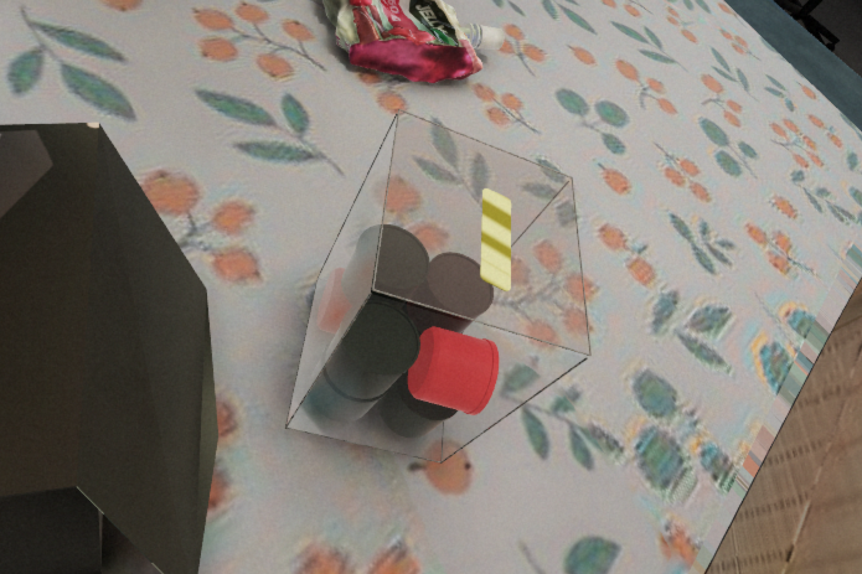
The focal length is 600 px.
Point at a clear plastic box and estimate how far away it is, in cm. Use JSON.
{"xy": [514, 229], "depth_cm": 20.3}
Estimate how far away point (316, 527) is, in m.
0.238
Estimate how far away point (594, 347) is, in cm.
35.0
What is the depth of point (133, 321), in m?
0.172
